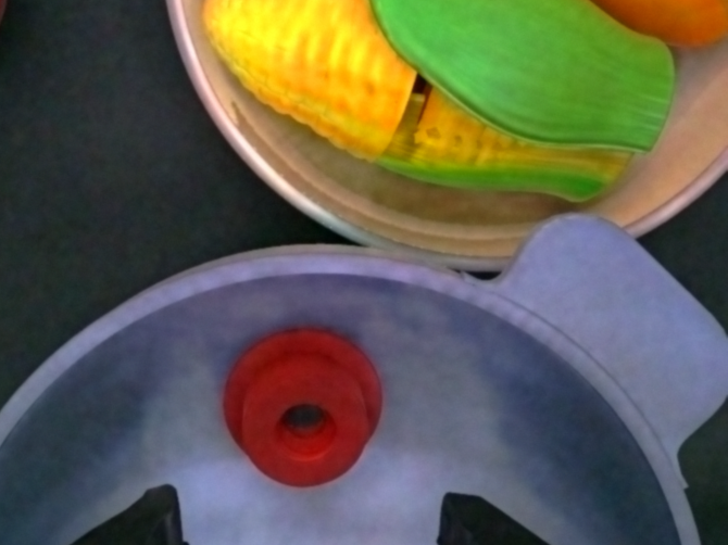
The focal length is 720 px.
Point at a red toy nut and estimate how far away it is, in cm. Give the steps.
Position in the image: (267, 378)
Edges: (249, 458), (359, 348)
Span in the image = √((359 - 249)² + (458 - 348)²) = 156 px
Real span ≈ 3.1 cm
Distance = focal length × real span / span in the image = 720 × 3.1 / 156 = 14.3 cm
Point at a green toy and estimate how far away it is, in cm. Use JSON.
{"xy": [622, 79], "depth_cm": 11.9}
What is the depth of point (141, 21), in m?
0.16
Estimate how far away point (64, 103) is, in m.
0.16
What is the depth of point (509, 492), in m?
0.15
